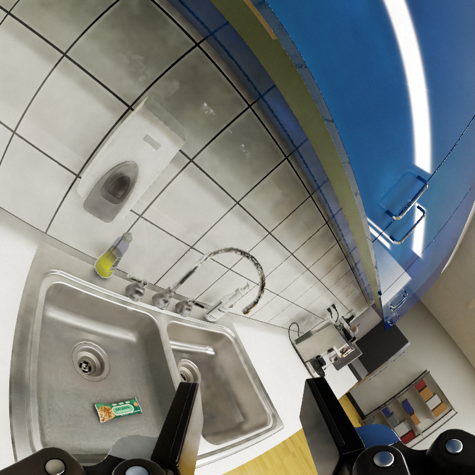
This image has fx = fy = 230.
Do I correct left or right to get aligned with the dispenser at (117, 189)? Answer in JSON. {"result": "left"}
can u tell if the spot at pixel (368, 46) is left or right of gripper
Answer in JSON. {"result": "right"}
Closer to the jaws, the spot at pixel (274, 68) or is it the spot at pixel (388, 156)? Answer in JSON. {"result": "spot at pixel (388, 156)"}
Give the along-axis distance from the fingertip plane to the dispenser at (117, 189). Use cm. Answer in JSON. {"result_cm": 34.3}
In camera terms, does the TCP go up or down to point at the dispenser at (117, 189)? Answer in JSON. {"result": "up"}
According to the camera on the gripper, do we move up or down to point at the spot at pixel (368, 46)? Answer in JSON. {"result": "up"}
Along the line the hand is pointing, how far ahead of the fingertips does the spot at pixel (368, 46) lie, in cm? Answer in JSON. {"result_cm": 8.8}
